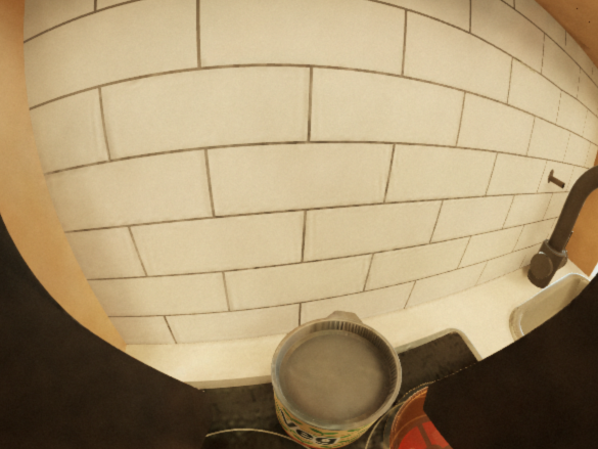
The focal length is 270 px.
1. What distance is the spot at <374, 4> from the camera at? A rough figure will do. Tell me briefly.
It's roughly 9cm from the lens.
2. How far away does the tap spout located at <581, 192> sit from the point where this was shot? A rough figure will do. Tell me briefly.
17cm.
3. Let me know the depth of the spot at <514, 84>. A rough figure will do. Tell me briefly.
Depth: 13cm.
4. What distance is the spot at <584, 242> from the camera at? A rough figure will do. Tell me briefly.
Estimated at 24cm.
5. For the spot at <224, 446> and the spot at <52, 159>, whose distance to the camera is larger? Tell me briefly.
The spot at <224, 446> is the farther one.
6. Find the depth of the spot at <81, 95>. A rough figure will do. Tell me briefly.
Approximately 8cm.
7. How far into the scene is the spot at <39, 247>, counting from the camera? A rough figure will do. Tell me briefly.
9cm from the camera.
